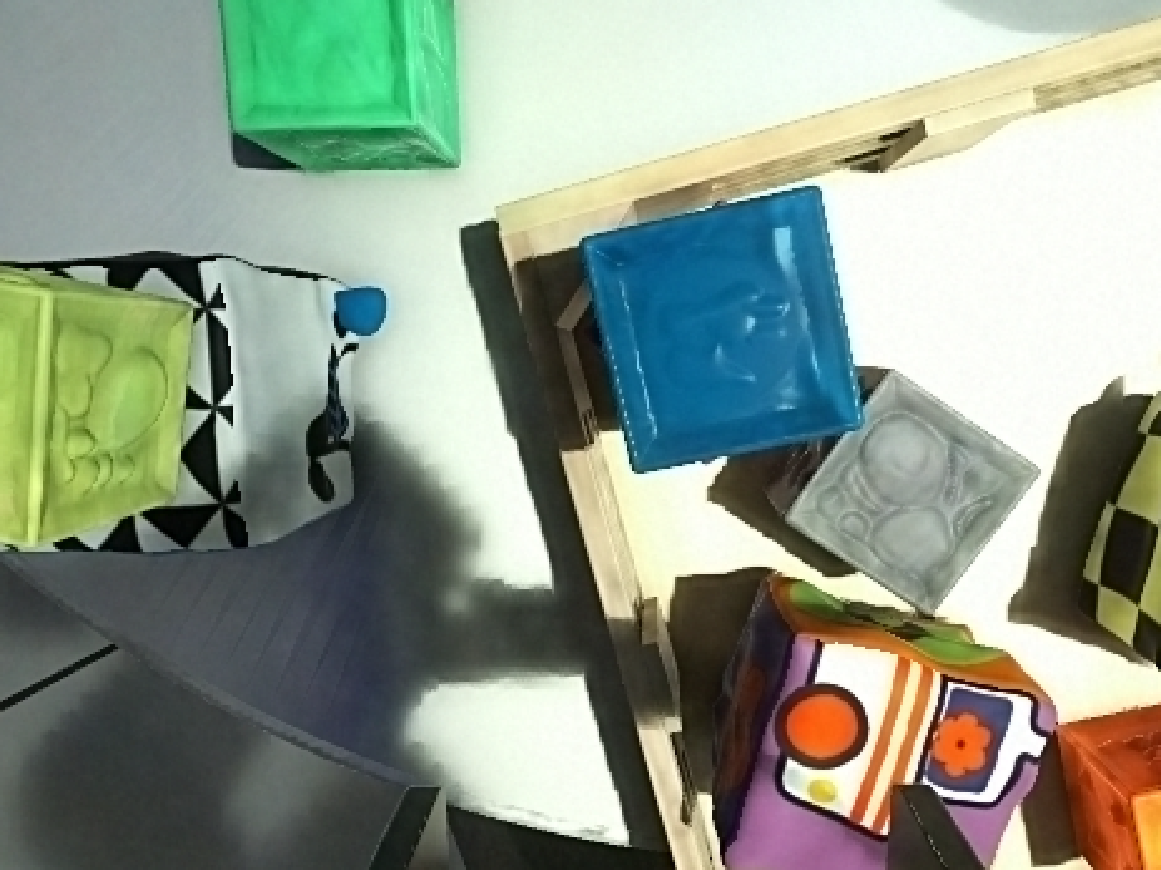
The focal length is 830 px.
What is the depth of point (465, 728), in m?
0.321
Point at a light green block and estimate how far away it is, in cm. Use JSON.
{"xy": [46, 372], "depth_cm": 16.7}
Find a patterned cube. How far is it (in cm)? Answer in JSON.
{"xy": [272, 460], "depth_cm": 23.9}
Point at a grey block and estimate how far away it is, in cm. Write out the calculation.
Position in the image: (883, 507)
Endpoints: (846, 561), (952, 406)
Span in pixels = sqrt((952 - 846)**2 + (561 - 406)**2) = 188 px
Actual span ~ 5.3 cm
Distance from the camera = focal length * actual span / span in pixels = 830 * 5.3 / 188 = 23.4 cm
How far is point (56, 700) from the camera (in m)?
0.756
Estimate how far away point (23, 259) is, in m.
0.296
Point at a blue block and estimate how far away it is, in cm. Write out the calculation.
Position in the image: (728, 312)
Endpoints: (699, 210), (752, 451)
Span in pixels = sqrt((752 - 699)**2 + (451 - 210)**2) = 247 px
Actual span ~ 5.4 cm
Distance from the camera = focal length * actual span / span in pixels = 830 * 5.4 / 247 = 18.1 cm
